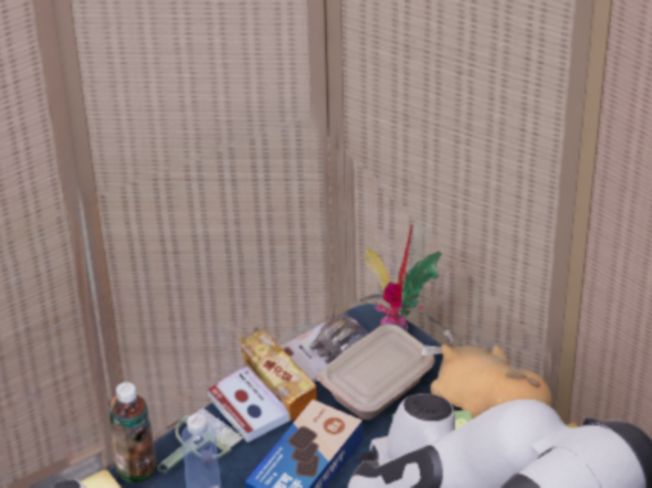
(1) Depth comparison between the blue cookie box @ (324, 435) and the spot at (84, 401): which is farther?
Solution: spot at (84, 401)
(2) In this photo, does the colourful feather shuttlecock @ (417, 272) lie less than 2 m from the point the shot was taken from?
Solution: nope
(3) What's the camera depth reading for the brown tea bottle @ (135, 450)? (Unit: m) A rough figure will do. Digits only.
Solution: 3.1
